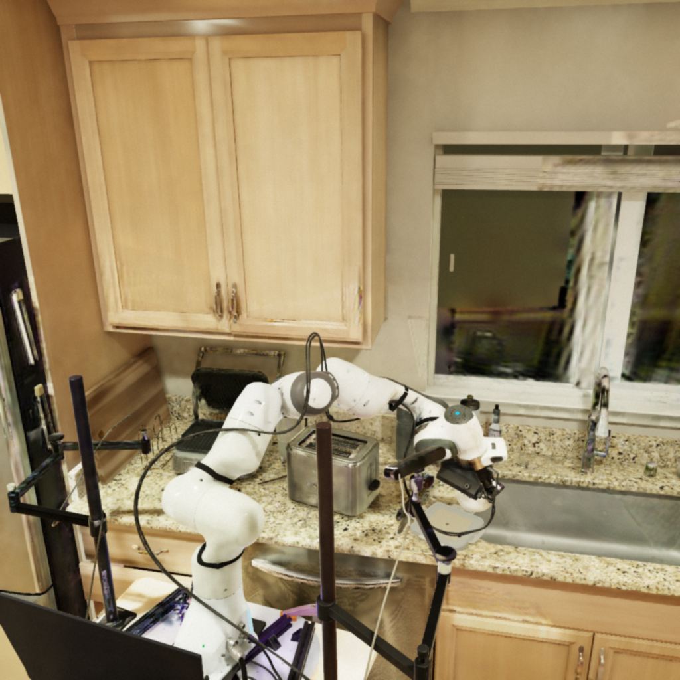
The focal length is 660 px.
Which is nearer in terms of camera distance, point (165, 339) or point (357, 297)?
point (357, 297)

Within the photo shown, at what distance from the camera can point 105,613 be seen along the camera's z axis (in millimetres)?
1612

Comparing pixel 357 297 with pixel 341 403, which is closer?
pixel 341 403

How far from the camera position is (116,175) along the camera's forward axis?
2.009 meters

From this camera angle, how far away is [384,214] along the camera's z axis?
215.5cm

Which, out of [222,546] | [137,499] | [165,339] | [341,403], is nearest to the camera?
[222,546]

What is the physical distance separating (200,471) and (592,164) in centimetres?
145.5

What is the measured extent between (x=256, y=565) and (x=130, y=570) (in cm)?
42.6

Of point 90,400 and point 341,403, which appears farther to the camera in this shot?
point 90,400

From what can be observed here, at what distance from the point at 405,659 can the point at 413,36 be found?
1693mm

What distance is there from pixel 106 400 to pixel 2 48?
108.6cm

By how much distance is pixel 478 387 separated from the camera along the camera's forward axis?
2.392 meters

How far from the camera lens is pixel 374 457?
6.649 ft

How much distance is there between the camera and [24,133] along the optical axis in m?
1.786

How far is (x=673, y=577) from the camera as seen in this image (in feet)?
5.709

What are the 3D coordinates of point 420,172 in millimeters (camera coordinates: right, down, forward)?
(259, -535, 2121)

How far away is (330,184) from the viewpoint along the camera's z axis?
6.148 ft

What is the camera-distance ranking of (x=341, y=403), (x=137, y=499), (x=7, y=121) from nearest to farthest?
(x=137, y=499) < (x=341, y=403) < (x=7, y=121)

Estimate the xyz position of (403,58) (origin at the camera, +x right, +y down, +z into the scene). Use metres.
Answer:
(0.193, -0.857, 2.017)

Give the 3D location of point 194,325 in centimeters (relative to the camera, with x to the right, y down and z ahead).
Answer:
(-46.5, -4.6, 211.8)

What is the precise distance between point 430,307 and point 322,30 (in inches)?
38.53

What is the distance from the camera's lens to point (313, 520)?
1.992 metres

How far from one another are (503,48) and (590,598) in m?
1.579
